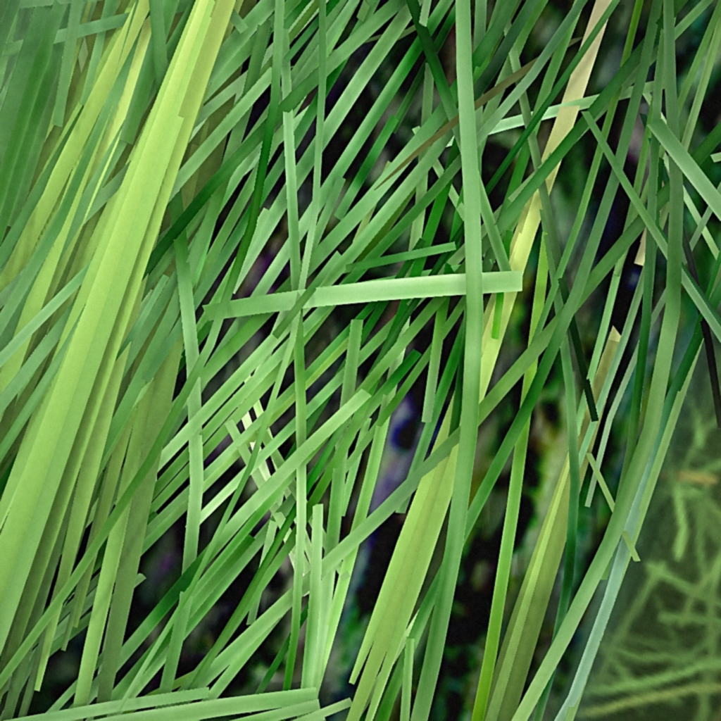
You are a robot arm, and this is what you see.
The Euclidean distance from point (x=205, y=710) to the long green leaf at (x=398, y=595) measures 6.4cm.
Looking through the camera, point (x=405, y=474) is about 24.7cm away.
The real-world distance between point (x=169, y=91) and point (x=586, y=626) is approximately 19.1cm.
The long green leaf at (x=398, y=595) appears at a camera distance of 23.9cm.
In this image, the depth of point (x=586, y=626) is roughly 24.3cm.
